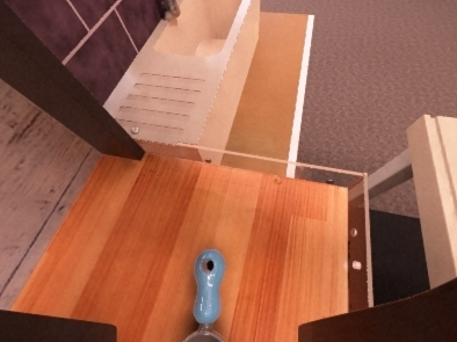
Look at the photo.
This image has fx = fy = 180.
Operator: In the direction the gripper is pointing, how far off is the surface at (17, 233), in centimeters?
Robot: 7.0 centimeters
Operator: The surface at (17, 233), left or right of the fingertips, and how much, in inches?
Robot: 6.4 inches to the left
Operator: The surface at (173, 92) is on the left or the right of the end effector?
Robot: Left
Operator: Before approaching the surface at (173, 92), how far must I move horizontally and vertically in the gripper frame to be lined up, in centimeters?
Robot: 6.0 centimeters to the left, then 16.3 centimeters up
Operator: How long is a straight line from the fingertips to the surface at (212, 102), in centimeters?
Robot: 19.2 centimeters
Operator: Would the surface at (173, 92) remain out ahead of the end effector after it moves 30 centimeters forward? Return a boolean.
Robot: False
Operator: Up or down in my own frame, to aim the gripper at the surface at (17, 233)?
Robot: Up
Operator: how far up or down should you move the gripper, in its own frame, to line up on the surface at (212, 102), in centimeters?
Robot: 14.7 centimeters up
